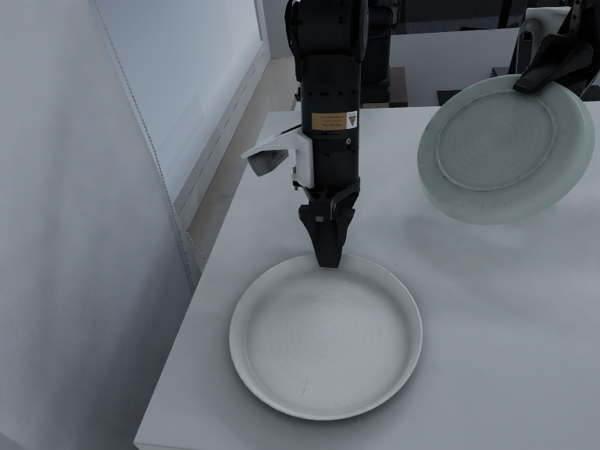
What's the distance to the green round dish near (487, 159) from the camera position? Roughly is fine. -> about 0.44 m
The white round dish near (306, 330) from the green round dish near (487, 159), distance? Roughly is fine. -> about 0.27 m
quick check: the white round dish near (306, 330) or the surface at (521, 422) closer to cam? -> the surface at (521, 422)
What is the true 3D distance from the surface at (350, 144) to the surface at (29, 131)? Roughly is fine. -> about 0.32 m
